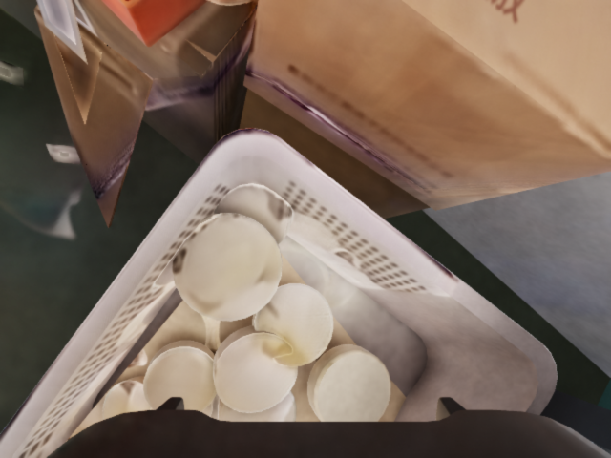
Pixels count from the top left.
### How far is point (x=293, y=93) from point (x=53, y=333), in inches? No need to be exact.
25 inches

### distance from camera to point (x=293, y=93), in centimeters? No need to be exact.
35 centimeters

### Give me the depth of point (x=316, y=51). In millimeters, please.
278 millimeters

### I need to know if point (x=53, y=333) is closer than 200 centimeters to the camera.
Yes

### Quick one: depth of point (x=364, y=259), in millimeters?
331 millimeters

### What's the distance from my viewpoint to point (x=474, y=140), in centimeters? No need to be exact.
28 centimeters

